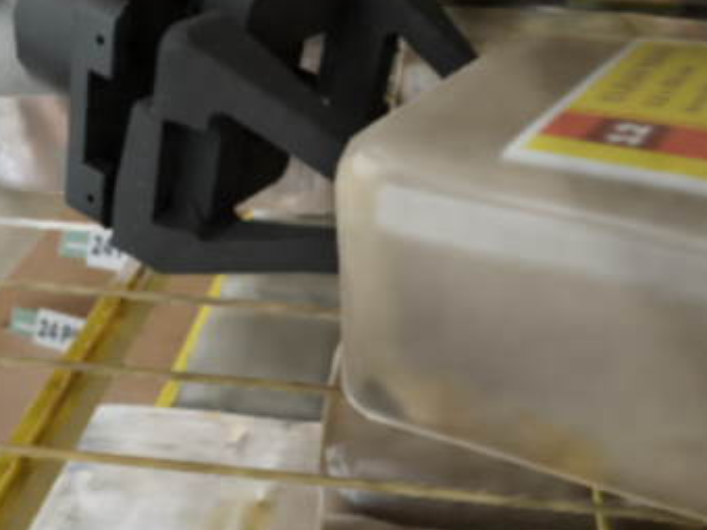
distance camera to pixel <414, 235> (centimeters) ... 19
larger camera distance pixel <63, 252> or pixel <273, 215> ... pixel <63, 252>
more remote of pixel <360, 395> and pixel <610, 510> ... pixel <610, 510>
